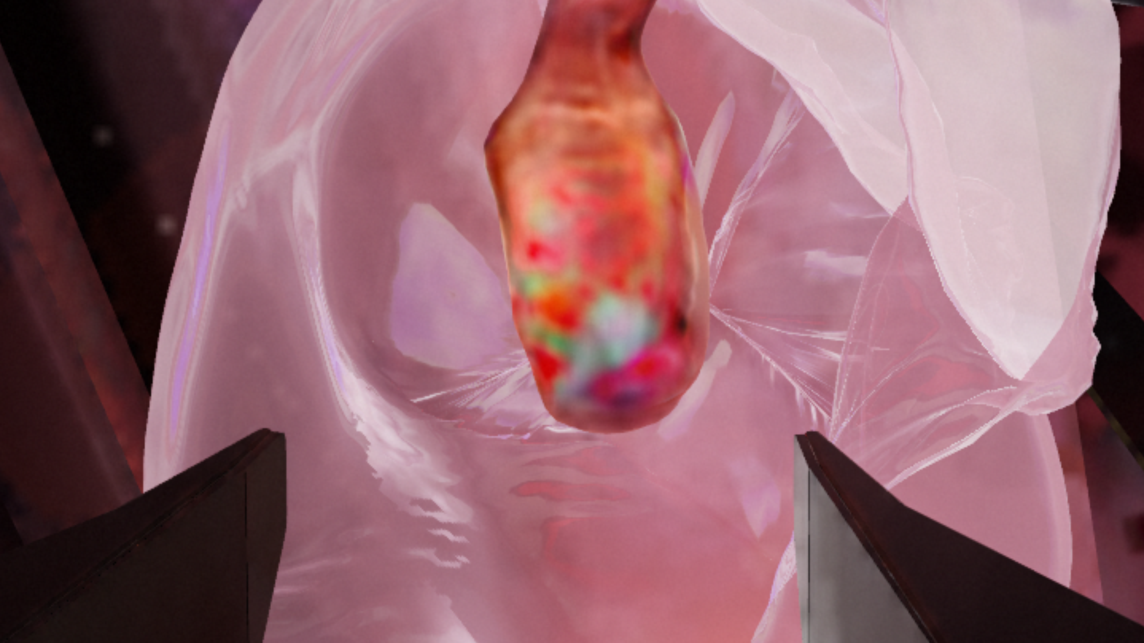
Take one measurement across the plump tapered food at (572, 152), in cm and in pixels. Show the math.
Physical size: about 4.8 cm
Opposite edges: (484, 157), (687, 147)
Size in pixels = sqrt((687 - 484)^2 + (157 - 147)^2) = 203 px
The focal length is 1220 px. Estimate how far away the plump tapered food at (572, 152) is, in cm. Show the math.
Distance = focal length * physical size / size in pixels = 1220 * 4.8 / 203 = 28.8 cm
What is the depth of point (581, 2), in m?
0.274
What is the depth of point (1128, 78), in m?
1.117
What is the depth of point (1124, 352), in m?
0.789
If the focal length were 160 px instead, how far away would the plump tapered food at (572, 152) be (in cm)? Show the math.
Distance = focal length * physical size / size in pixels = 160 * 4.8 / 203 = 3.8 cm
